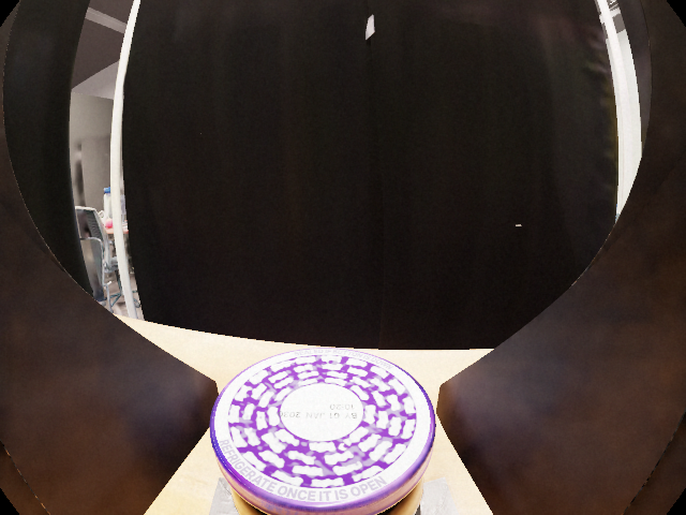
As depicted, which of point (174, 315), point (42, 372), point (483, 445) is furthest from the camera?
point (174, 315)

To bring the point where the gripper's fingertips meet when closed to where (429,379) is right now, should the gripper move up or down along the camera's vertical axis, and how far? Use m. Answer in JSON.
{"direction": "down", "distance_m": 0.082}

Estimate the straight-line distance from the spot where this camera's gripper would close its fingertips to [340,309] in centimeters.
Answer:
50.0

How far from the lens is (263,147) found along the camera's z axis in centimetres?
52.4

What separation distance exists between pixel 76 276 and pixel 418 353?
0.791m

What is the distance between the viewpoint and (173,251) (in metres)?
0.621

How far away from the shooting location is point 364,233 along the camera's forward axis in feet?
1.686

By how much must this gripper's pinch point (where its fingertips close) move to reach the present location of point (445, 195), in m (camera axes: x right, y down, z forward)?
(0.209, -0.169, 0.451)

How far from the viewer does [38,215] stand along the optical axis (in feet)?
1.171

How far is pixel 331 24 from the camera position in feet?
1.349

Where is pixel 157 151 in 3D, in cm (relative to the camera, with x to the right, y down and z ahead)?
(-41.9, -23.8, 51.6)

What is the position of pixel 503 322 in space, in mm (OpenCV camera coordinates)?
(371, 150, 576)

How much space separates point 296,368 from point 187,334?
13.09 inches

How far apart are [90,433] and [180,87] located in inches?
26.19

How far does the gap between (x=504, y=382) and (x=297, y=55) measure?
583 millimetres

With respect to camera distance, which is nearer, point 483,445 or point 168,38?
point 483,445

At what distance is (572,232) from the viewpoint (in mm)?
496

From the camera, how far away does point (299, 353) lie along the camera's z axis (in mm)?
99

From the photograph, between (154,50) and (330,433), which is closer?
(330,433)

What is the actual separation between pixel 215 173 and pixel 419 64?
1.585ft

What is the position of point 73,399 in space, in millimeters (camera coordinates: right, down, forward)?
(-45, 24, 28)

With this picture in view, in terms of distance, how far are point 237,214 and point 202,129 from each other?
0.678 ft

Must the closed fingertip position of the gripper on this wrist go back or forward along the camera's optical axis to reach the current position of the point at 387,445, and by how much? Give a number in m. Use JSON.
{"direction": "back", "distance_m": 0.023}

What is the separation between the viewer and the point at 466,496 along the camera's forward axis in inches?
5.34

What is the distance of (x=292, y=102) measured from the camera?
47.8 cm

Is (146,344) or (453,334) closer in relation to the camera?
(146,344)

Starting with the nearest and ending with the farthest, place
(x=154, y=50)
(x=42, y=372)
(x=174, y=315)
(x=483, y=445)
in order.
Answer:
(x=42, y=372)
(x=483, y=445)
(x=154, y=50)
(x=174, y=315)
